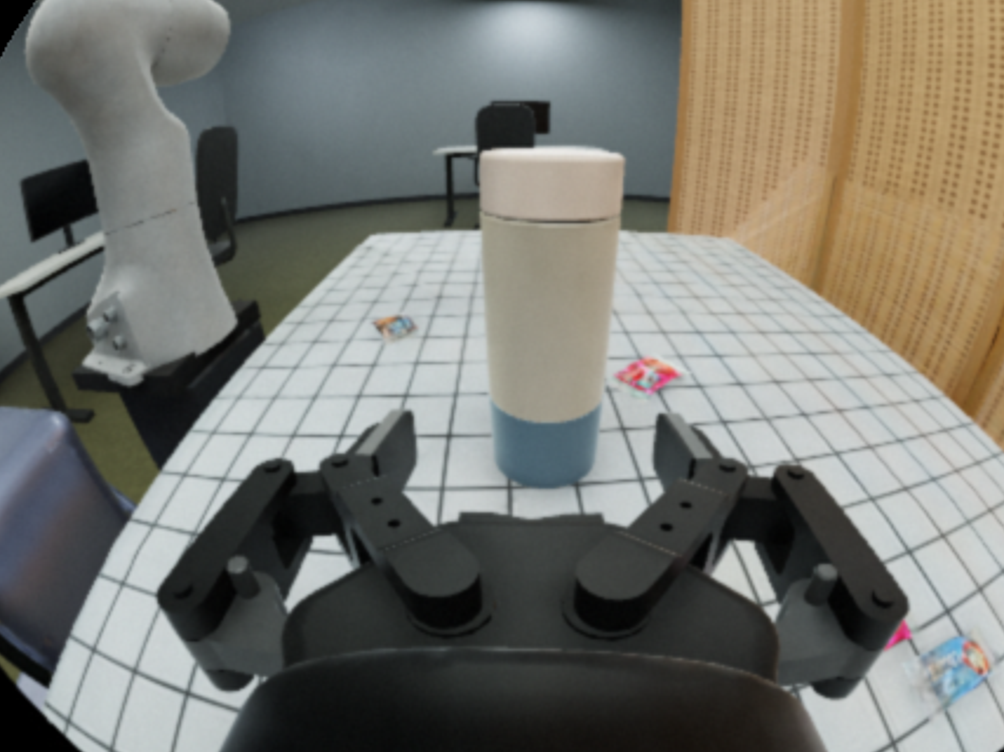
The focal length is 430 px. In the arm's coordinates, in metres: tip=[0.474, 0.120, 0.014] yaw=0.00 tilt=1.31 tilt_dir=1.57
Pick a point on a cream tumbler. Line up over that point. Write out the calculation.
Cream tumbler: pixel (544, 325)
Spot straight below the gripper: (534, 559)
Offset right in the picture ≈ 0.003 m
Offset up in the picture ≈ 0.046 m
Picture right, in the arm's axes = (cos(yaw), sin(yaw)) = (cos(0.00), sin(0.00)) = (1.000, 0.000)
Picture up, in the arm's axes = (-sin(yaw), cos(yaw)) = (0.000, 1.000)
Move = offset right × picture right + offset up × picture up = 0.003 × (1.000, 0.000) + 0.046 × (0.000, 1.000) = (0.003, 0.046) m
Target = tip + move = (0.474, 0.120) + (0.003, 0.046) = (0.477, 0.166) m
Distance to move = √(0.003² + 0.046²) = 0.046 m
Lined up before the move (within 0.02 m)? 0.046 ≥ 0.02, so no
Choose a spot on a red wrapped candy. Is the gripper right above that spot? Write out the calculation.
Red wrapped candy: pixel (631, 379)
Spot straight below the gripper: (534, 559)
Offset right in the picture ≈ 0.072 m
Offset up in the picture ≈ 0.154 m
Picture right, in the arm's axes = (cos(yaw), sin(yaw)) = (cos(0.00), sin(0.00)) = (1.000, 0.000)
Picture up, in the arm's axes = (-sin(yaw), cos(yaw)) = (0.000, 1.000)
Move = offset right × picture right + offset up × picture up = 0.072 × (1.000, 0.000) + 0.154 × (0.000, 1.000) = (0.072, 0.154) m
Target = tip + move = (0.474, 0.120) + (0.072, 0.154) = (0.546, 0.274) m
Distance to move = √(0.072² + 0.154²) = 0.170 m
Lined up (within 0.02 m)? 0.170 ≥ 0.02, so no
